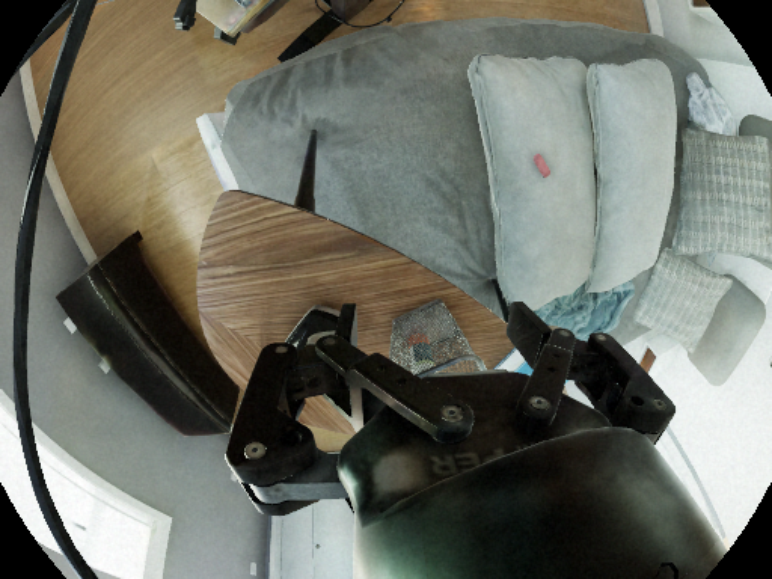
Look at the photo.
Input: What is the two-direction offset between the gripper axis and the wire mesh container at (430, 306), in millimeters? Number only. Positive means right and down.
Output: [29, 70]
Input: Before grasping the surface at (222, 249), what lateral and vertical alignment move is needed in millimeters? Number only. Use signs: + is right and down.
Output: [-198, -9]
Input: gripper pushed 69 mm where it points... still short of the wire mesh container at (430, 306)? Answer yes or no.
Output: Yes
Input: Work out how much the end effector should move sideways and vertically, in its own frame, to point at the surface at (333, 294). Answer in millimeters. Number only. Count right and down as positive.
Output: [-80, 54]
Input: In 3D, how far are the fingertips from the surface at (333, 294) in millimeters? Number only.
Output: 181
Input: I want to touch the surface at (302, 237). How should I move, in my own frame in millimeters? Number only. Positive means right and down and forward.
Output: [-106, -17, 132]
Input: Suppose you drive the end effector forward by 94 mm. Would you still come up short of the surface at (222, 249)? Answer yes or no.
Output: Yes
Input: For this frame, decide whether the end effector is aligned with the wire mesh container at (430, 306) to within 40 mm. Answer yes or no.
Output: No
